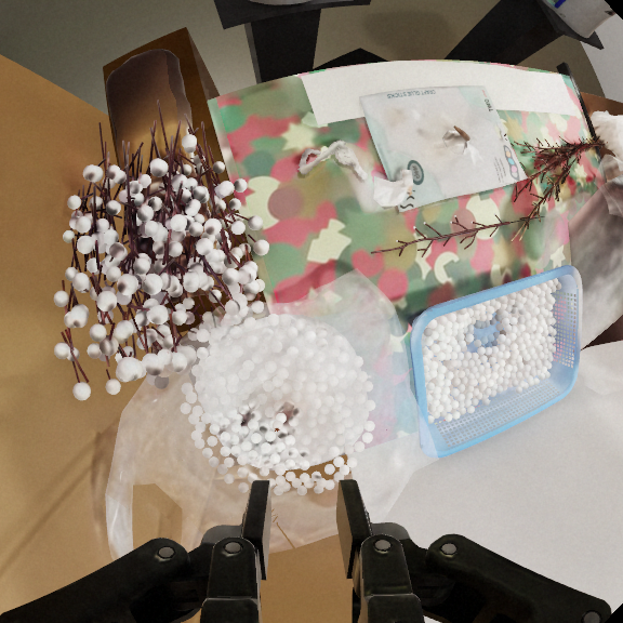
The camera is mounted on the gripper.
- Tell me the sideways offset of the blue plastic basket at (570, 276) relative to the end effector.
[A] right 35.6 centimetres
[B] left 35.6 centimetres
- A
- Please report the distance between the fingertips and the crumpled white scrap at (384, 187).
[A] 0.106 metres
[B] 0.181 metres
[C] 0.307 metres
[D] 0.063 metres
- C
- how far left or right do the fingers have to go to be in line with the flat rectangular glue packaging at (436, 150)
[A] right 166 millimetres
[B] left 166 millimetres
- A
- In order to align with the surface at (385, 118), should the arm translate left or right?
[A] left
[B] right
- B
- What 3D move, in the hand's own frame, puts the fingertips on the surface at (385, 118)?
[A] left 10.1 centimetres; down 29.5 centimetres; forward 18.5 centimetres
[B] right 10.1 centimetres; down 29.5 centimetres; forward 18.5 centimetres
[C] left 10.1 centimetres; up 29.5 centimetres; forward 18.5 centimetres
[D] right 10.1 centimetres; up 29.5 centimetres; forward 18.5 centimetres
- D
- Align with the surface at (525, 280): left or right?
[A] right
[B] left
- A
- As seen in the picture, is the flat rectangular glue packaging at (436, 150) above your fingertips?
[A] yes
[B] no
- A
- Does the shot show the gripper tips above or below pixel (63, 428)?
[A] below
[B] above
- A
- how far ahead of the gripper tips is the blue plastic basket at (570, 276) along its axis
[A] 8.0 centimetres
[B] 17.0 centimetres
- B
